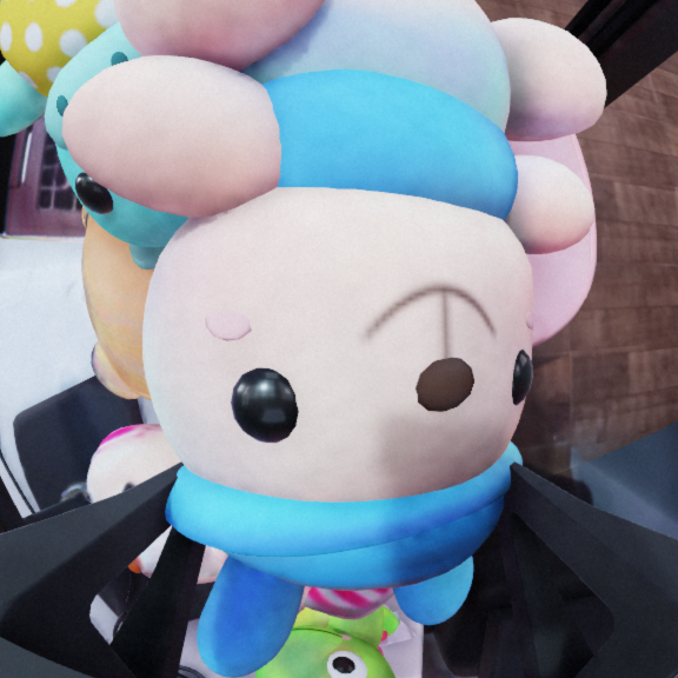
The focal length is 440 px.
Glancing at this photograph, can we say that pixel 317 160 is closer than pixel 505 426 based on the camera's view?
Yes

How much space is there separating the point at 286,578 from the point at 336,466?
36 mm

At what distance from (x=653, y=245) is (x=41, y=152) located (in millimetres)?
1633

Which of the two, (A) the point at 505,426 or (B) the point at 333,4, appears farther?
(A) the point at 505,426

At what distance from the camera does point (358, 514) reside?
0.262 feet

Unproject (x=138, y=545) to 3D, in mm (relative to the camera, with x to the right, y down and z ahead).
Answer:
(-38, 39, 71)

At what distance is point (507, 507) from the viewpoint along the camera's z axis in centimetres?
10.0

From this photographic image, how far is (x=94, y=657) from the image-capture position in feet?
0.17

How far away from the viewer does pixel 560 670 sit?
2.74 inches

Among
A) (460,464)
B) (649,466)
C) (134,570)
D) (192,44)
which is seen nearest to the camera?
(192,44)

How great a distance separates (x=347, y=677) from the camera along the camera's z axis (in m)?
0.23

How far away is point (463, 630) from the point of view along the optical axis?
2.081 feet

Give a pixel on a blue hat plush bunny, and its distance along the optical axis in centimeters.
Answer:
(280, 95), 7.0 centimeters

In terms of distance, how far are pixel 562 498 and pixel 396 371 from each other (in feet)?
0.15

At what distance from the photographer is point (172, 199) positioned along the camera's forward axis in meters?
0.07

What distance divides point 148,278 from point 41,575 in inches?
5.65

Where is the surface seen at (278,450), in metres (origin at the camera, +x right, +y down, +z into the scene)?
(-0.011, 0.019, 0.075)

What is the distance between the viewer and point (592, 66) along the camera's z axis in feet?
0.30
